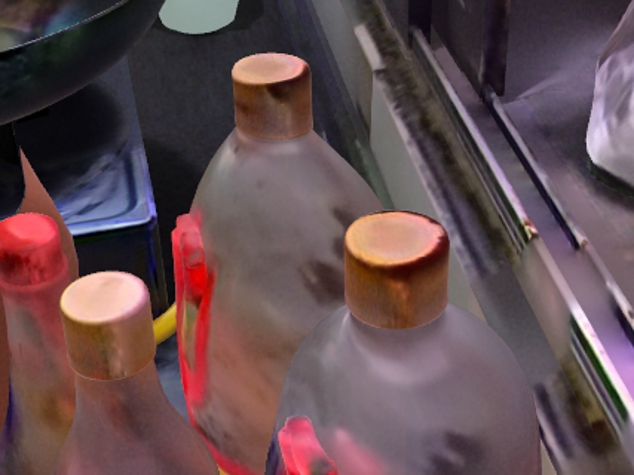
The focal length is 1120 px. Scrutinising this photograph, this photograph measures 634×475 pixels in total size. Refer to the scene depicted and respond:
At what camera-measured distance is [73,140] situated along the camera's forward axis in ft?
2.67

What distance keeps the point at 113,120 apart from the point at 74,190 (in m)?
0.10

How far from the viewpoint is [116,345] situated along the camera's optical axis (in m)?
0.40

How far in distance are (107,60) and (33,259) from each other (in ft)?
0.89

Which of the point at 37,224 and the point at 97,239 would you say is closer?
the point at 37,224

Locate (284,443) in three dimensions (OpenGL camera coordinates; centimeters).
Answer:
(-1.1, -6.9, -37.5)

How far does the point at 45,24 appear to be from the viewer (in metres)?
0.84

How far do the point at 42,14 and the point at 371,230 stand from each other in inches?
21.93

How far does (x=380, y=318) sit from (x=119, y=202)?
15.88 inches

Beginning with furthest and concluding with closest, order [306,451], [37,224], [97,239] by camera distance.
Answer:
[97,239], [37,224], [306,451]

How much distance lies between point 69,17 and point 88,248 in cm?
21.4

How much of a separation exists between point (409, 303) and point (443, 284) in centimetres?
1.4

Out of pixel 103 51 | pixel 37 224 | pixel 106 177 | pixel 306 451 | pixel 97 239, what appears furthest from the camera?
pixel 106 177

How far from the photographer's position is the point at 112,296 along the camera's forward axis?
404 mm

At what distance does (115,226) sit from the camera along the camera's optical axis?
2.367 ft

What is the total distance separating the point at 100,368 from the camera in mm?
403

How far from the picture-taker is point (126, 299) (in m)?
0.40

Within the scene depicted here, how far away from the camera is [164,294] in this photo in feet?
2.48

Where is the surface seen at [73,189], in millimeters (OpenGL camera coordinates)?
(-163, 32, -751)

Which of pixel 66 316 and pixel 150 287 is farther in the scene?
pixel 150 287

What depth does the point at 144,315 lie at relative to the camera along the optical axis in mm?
403

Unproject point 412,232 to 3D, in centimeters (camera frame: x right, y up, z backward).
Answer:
(3.2, 0.2, -37.6)

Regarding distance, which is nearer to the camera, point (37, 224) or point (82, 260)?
point (37, 224)
